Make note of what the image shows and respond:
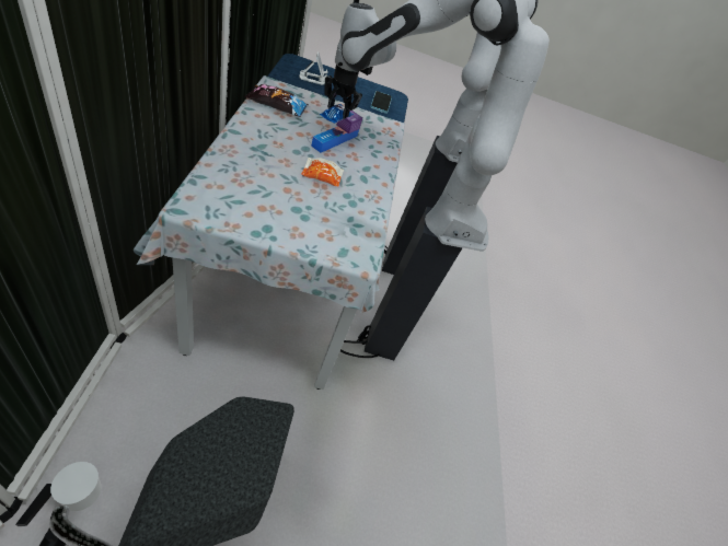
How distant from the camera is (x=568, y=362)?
7.255 feet

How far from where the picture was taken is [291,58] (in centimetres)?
193.3

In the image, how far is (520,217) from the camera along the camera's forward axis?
9.663ft

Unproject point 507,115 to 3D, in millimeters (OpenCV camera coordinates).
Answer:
(363, -399, 1086)

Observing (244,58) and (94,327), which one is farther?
(244,58)

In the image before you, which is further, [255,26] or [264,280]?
[255,26]

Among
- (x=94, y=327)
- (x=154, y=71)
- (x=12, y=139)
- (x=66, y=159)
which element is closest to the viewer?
(x=12, y=139)

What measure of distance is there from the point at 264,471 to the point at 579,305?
2.08 m

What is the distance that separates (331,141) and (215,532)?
1179 mm

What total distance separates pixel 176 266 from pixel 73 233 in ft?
0.88

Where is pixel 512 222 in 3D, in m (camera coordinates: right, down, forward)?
(0.993, -0.338, 2.880)

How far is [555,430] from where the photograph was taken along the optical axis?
1.94 meters

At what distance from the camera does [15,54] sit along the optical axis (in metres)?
0.82

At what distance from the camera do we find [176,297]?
146.0cm

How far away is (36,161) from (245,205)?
47.2cm

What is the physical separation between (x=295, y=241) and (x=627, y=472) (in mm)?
1772

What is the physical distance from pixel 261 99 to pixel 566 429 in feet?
6.17

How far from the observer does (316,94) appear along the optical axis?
178.3cm

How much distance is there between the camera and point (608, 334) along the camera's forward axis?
7.948 feet

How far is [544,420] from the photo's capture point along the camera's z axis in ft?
6.41

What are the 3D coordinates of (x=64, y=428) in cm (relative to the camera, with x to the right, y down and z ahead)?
(-92.2, 47.7, 142.8)

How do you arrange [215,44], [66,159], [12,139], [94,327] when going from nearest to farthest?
[12,139] → [66,159] → [215,44] → [94,327]

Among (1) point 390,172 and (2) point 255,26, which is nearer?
(1) point 390,172
